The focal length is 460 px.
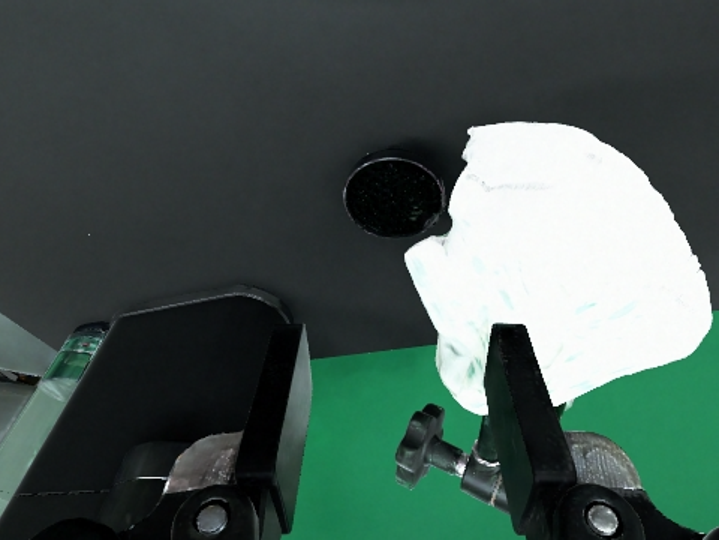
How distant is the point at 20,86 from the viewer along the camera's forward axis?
40.0 centimetres

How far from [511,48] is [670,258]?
18.9 cm

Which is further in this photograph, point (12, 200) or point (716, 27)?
point (12, 200)

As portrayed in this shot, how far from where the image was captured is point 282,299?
576 millimetres

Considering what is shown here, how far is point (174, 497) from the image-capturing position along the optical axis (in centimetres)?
7.7

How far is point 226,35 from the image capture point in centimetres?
34.7

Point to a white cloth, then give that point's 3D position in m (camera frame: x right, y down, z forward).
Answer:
[586,281], at (0.108, 0.005, 0.212)

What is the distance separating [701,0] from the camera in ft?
0.952

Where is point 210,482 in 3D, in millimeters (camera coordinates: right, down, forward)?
(-25, 36, 79)

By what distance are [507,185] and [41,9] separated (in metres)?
0.362

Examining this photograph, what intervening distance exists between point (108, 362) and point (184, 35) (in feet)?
1.269

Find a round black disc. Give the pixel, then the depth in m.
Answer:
[385, 210], 0.409 m

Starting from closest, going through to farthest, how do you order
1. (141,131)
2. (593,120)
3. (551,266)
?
(551,266) < (593,120) < (141,131)

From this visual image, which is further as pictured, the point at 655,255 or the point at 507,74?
the point at 507,74

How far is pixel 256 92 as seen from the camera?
1.238ft

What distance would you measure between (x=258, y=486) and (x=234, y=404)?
41.8 cm

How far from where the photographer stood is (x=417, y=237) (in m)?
0.474

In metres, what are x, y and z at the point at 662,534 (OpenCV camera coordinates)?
(0.047, 0.041, 0.068)

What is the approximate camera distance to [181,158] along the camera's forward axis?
1.427ft
